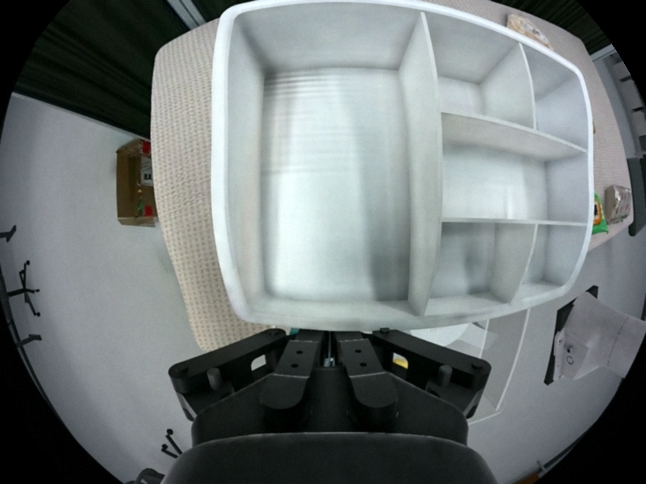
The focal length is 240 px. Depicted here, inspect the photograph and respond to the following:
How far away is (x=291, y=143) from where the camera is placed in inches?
4.83

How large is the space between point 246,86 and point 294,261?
9.4cm

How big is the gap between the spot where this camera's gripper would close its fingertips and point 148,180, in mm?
1072

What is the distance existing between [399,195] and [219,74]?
105 millimetres

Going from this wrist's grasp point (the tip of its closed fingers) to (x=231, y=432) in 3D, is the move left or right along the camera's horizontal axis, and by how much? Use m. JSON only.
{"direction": "left", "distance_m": 0.029}

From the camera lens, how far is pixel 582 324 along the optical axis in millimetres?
258

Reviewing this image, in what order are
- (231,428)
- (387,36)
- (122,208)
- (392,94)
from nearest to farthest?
(231,428)
(387,36)
(392,94)
(122,208)

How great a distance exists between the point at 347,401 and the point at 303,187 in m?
0.101

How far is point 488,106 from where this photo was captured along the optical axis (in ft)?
0.360

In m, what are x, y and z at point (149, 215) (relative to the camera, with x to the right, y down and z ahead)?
(-0.735, -0.111, 0.835)

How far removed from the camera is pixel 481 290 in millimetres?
127

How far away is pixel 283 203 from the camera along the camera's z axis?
0.414 feet

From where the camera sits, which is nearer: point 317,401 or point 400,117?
point 317,401

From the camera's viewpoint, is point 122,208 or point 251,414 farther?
point 122,208

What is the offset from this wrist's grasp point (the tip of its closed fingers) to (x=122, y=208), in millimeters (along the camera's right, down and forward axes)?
(-927, -203, 681)

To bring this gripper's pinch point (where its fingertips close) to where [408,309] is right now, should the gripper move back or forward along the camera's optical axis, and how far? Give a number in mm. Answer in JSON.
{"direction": "back", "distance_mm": 36}

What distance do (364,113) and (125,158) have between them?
4.111ft

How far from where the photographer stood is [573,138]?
0.275 feet

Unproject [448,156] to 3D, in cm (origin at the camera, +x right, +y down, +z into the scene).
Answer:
(7.2, -4.9, 12.0)

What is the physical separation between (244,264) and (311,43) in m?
0.117

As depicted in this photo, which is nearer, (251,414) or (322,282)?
(251,414)

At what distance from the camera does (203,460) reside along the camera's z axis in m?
0.023

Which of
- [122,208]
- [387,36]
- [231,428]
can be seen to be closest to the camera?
[231,428]

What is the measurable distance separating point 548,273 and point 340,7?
204 mm

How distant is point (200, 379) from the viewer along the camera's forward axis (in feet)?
0.237

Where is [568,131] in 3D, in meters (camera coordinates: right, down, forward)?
(0.160, -0.072, 0.086)

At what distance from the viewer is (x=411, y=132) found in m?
0.112
